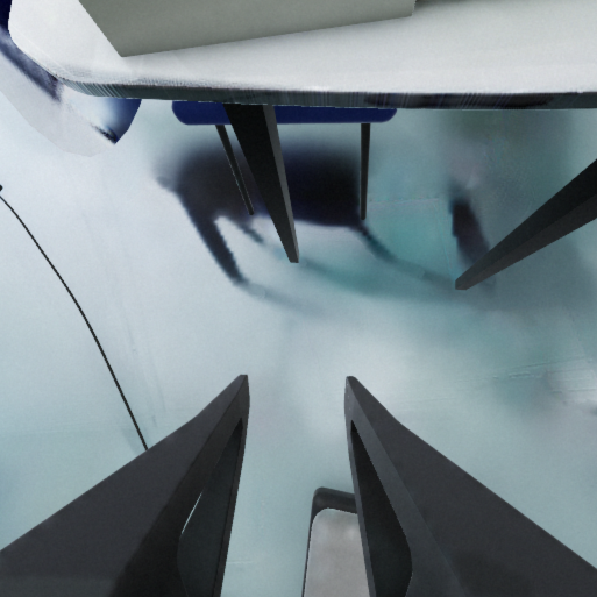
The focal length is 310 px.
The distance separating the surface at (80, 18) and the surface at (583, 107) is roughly 0.312 m.
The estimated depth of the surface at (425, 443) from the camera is 0.069 m.
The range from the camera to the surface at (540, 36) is 0.162 m.
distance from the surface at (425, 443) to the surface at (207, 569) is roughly 0.063 m
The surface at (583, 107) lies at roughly 0.164 m from the camera.
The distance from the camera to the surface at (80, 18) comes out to 0.199 m.
